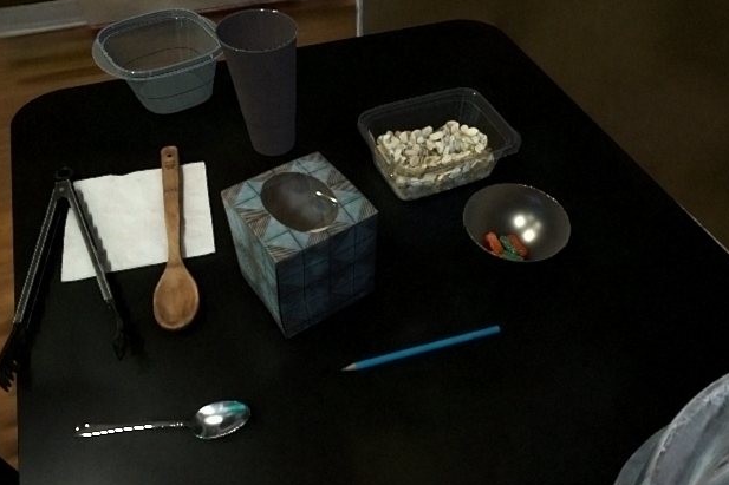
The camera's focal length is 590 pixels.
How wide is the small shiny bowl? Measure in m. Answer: 0.122 m
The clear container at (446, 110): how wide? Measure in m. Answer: 0.184 m
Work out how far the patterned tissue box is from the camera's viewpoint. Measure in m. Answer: 0.555 m
